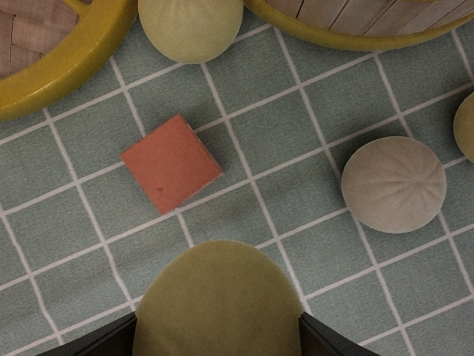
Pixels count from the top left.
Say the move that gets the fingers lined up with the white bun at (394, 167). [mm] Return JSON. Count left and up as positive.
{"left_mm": -81, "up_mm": 24}
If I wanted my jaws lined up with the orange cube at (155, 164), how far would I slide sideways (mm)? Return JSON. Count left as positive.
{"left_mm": 32}
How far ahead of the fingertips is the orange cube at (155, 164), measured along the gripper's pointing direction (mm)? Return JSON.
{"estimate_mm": 62}
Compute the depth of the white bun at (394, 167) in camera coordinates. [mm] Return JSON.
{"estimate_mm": 141}
